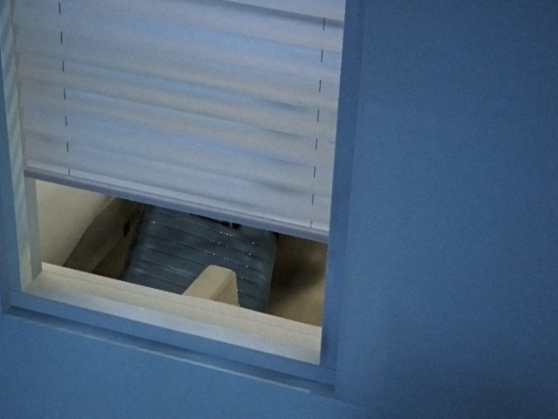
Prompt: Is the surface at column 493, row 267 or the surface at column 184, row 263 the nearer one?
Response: The surface at column 493, row 267.

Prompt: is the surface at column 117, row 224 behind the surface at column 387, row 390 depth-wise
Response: Yes.

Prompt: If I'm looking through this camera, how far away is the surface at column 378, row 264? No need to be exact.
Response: Approximately 2.6 meters.

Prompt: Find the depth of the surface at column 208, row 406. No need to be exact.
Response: Approximately 2.9 meters.

